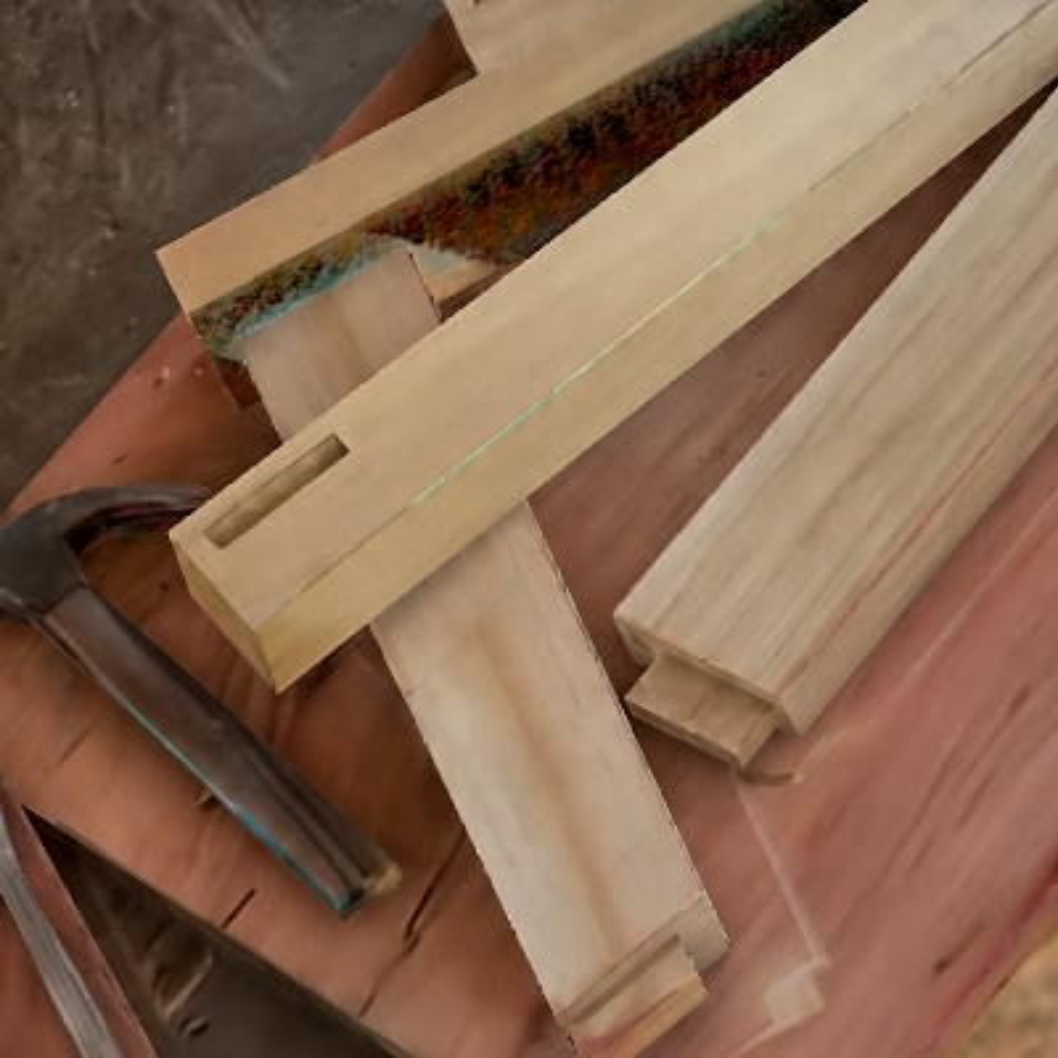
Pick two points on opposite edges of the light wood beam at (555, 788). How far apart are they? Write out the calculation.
True size ≈ 7.6 cm
Edges: (468, 830), (640, 748)
Size in pixels = √((640 - 468)² + (830 - 748)²) = 191 px
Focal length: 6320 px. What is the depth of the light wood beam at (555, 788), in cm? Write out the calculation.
Distance from the camera = focal length · true size / size in pixels = 6320 · 7.6 / 191 = 251.5 cm
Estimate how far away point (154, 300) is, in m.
2.77
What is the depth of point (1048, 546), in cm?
255.1
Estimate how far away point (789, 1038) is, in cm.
245.5
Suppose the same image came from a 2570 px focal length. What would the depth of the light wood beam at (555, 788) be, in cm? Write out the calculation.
Distance from the camera = focal length · true size / size in pixels = 2570 · 7.6 / 191 = 102.3 cm
